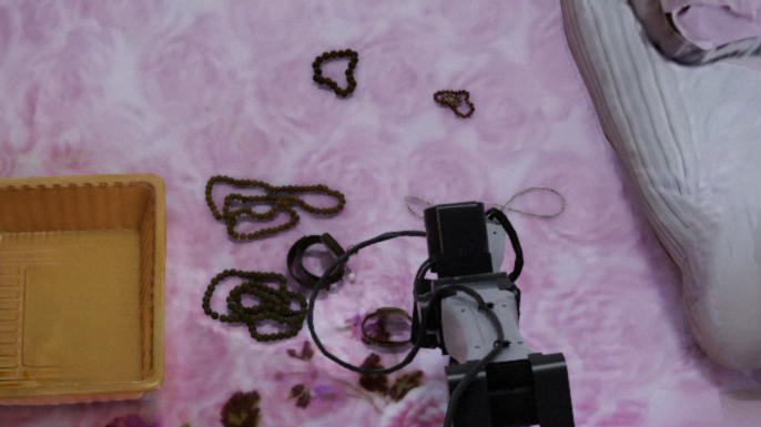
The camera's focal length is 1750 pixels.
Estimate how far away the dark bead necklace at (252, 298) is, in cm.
197.5
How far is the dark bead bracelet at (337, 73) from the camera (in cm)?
208.1
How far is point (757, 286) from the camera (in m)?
1.75
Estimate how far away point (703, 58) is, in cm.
187.0
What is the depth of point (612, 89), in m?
1.92
